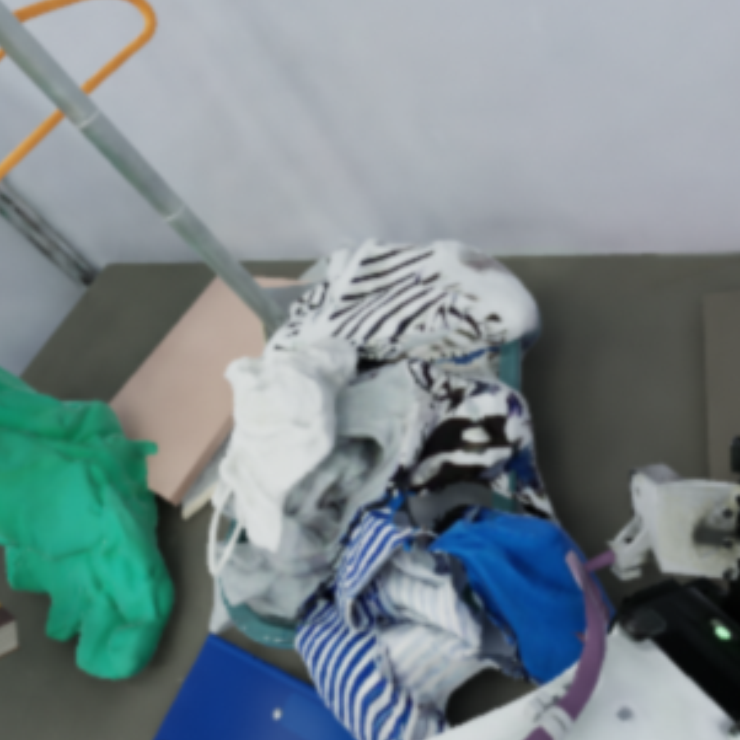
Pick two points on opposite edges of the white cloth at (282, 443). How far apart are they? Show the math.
Actual size ≈ 15.1 cm
Edge pixels: (272, 552), (292, 349)
Size in pixels = √((292 − 272)² + (552 − 349)²) = 204 px
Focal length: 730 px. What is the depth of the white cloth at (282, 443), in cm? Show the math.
Depth = focal length × actual size / size in pixels = 730 × 15.1 / 204 = 54.0 cm
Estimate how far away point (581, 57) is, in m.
0.59
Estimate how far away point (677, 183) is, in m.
0.66
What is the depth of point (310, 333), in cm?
67.0
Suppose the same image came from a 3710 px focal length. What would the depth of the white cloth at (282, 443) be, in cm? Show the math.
Depth = focal length × actual size / size in pixels = 3710 × 15.1 / 204 = 274.6 cm
